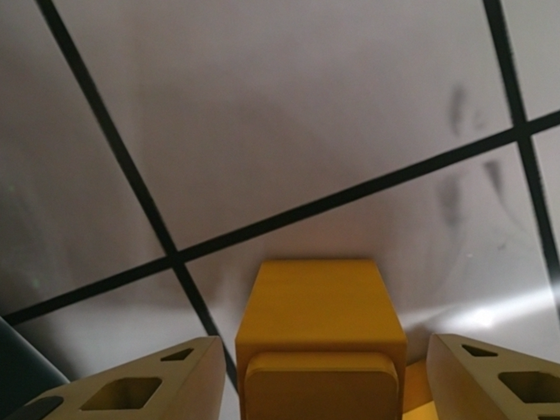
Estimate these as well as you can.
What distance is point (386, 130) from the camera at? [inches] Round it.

4

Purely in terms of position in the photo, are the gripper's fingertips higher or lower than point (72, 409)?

higher

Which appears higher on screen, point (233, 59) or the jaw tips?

point (233, 59)

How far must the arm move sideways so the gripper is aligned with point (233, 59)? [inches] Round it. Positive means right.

-1

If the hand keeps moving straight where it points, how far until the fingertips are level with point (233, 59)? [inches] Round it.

1

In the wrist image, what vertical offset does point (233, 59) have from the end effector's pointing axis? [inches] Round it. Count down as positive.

-3

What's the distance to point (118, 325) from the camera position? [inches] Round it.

4

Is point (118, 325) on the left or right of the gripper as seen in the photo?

left

